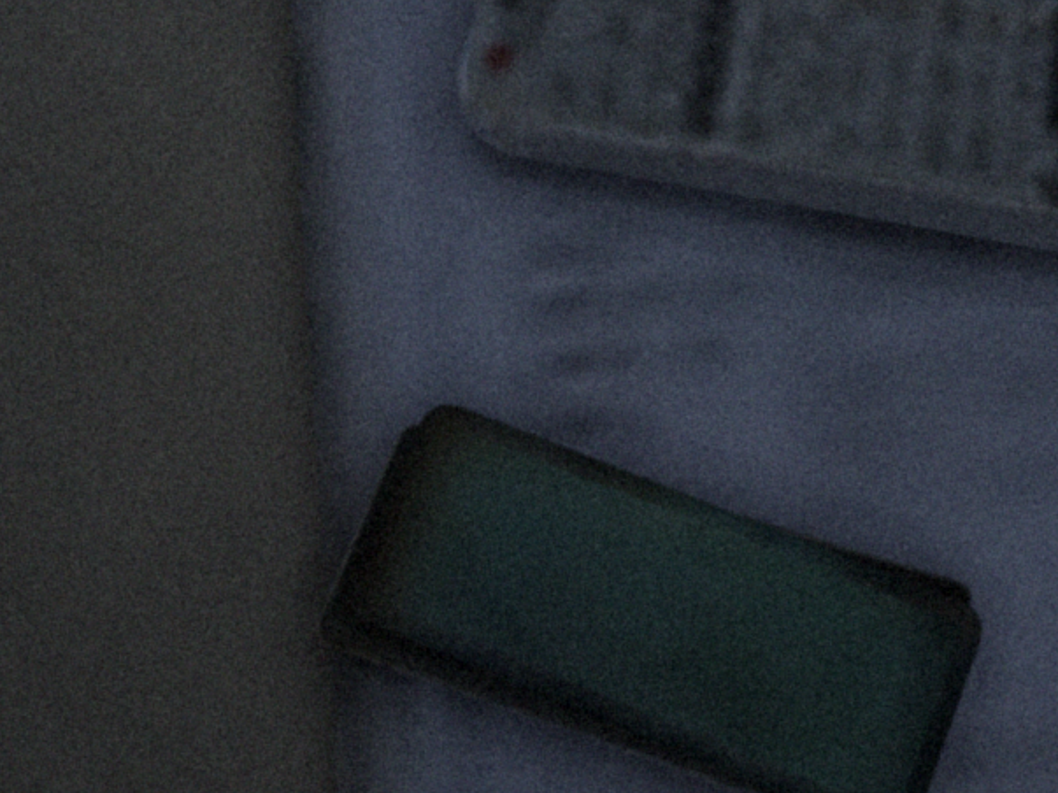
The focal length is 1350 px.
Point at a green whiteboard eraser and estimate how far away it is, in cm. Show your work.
Position in the image: (639, 621)
Edges: (363, 514), (952, 722)
Apparent size = sqrt((952 - 363)**2 + (722 - 514)**2) = 625 px
True size ~ 10.6 cm
Depth = focal length * true size / apparent size = 1350 * 10.6 / 625 = 22.9 cm
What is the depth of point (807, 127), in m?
0.26
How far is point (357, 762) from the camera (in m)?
0.25
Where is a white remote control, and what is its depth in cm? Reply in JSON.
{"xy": [890, 128], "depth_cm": 25.8}
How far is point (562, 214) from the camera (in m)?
0.28
